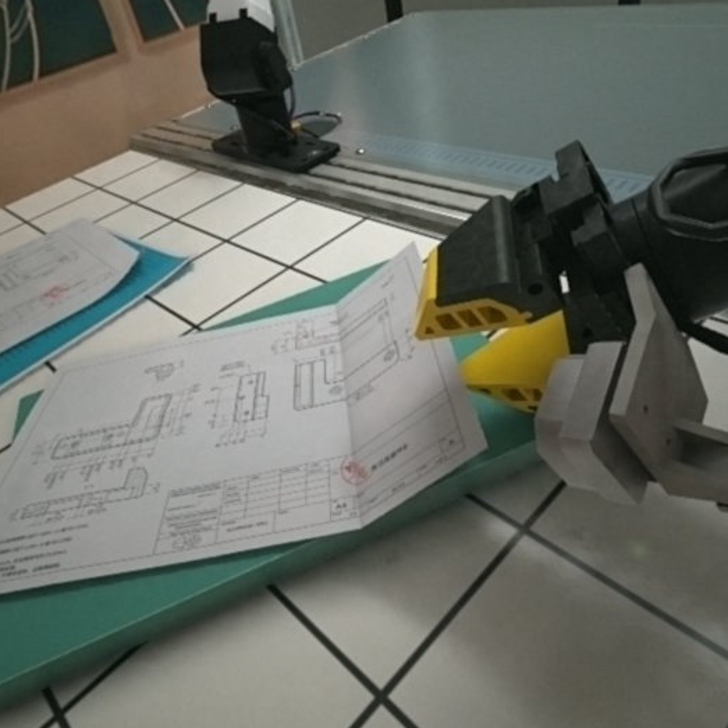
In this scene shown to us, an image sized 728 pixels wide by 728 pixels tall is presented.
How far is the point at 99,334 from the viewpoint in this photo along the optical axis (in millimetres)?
499

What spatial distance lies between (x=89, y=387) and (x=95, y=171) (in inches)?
20.70

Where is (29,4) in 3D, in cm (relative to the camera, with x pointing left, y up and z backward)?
(44.9, 48.2, -78.4)

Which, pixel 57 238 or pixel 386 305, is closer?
pixel 386 305

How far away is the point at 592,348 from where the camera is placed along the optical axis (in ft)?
0.68

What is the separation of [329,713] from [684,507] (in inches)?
7.25

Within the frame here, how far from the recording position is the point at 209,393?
0.39 metres

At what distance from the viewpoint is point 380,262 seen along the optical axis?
1.670 feet

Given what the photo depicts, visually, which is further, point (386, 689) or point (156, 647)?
point (156, 647)

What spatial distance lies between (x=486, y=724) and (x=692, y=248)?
0.630ft

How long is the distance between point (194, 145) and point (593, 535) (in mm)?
764

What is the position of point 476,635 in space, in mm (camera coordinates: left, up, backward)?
(-47, -114, -264)

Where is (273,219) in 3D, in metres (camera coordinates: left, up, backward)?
(0.092, 0.147, -0.610)

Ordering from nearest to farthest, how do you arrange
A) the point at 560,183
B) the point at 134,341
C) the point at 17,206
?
the point at 560,183
the point at 134,341
the point at 17,206

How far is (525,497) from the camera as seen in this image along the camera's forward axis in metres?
0.31

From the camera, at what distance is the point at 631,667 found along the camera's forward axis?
9.66 inches

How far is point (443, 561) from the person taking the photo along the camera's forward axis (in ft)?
0.96

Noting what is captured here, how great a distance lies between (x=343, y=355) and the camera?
0.40 metres

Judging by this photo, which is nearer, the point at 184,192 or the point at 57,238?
the point at 57,238

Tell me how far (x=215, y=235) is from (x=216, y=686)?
0.44m

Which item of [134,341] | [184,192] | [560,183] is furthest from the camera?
[184,192]

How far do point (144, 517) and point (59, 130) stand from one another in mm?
770

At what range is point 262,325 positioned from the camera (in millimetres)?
449
